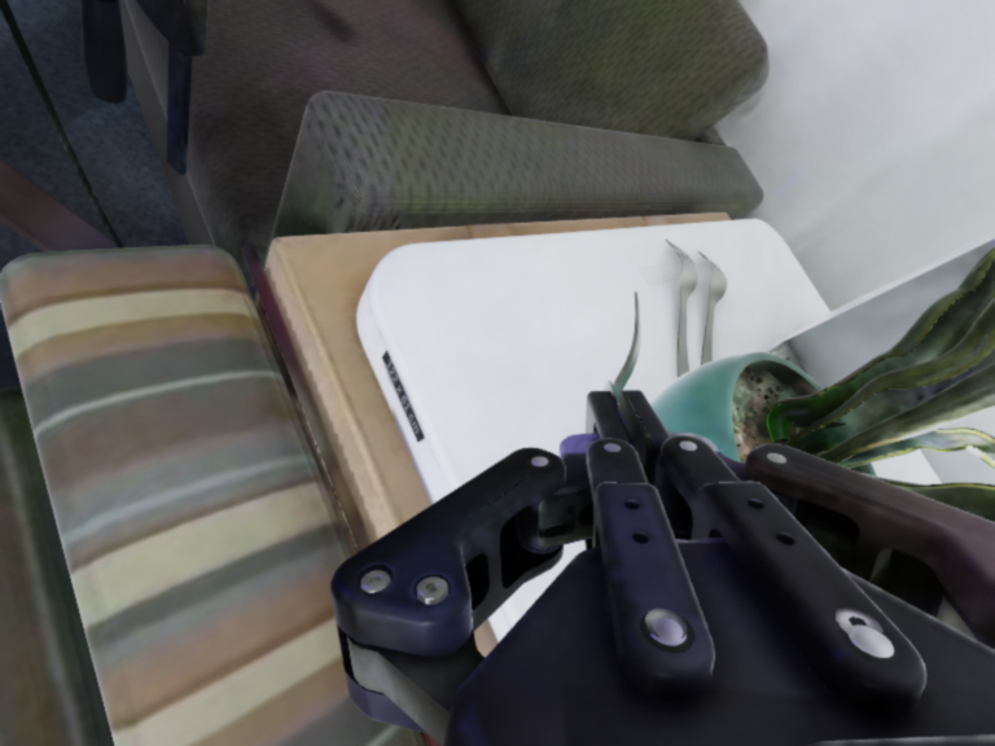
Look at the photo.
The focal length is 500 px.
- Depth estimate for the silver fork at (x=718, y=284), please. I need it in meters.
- The distance between the lens and the silver fork at (x=718, y=284) is 0.47 m.
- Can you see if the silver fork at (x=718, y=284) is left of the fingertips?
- no
